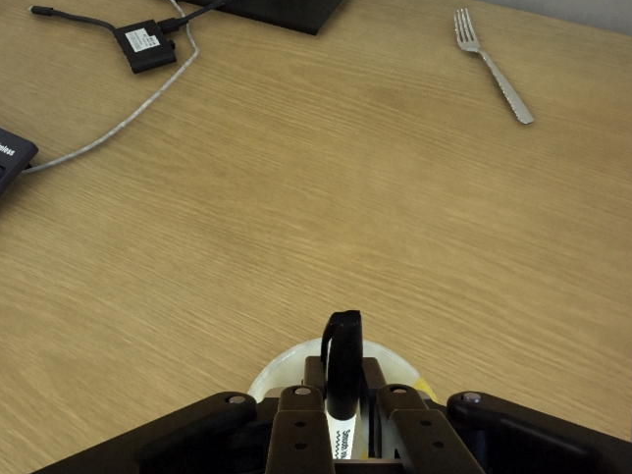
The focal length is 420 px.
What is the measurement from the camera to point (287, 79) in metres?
0.501

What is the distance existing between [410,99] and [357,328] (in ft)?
1.316

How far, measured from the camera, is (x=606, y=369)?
30.7 centimetres

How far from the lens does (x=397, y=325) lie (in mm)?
327

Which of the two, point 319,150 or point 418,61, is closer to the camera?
point 319,150

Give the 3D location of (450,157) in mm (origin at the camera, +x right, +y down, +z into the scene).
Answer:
(137, -80, 428)

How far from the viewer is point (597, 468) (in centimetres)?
7.9

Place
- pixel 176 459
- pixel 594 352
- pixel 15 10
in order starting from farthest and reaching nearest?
pixel 15 10, pixel 594 352, pixel 176 459

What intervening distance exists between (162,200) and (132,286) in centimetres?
9.2

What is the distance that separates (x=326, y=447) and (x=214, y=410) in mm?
37

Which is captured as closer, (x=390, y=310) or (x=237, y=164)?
(x=390, y=310)

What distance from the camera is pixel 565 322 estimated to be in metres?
0.328

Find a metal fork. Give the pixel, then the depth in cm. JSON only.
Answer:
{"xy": [520, 109], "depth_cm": 46.0}

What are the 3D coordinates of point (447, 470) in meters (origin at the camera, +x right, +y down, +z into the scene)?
(0.022, 0.039, 0.068)

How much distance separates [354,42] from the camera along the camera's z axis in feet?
1.775

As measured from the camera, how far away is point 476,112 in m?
0.466

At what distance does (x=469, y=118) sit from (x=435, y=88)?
0.058m

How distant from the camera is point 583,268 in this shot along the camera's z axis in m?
0.355

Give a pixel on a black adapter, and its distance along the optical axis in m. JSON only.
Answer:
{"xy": [140, 37], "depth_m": 0.523}
